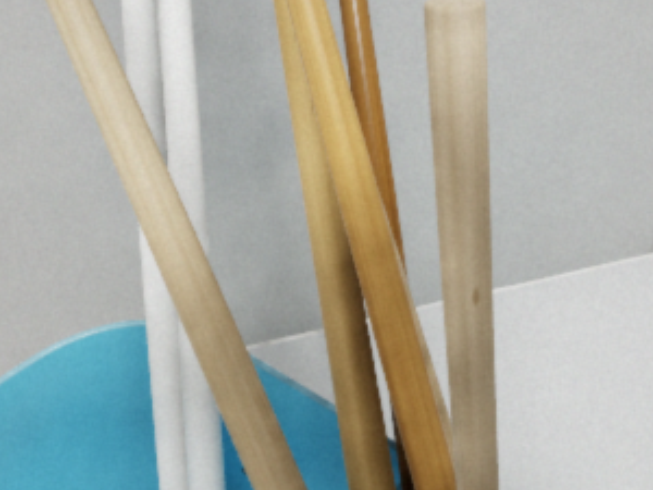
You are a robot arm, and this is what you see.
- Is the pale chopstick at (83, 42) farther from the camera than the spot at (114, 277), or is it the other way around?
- I think the spot at (114, 277).
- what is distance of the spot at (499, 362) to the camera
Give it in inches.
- I'd say 11.7 inches.
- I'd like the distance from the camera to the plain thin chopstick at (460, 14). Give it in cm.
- Somewhere near 5.5 centimeters.
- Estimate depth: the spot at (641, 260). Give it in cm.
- 32.1 centimeters, roughly.
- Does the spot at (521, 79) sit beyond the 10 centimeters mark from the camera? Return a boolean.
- true
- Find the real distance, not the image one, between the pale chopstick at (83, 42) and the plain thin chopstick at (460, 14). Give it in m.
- Just about 0.063 meters.
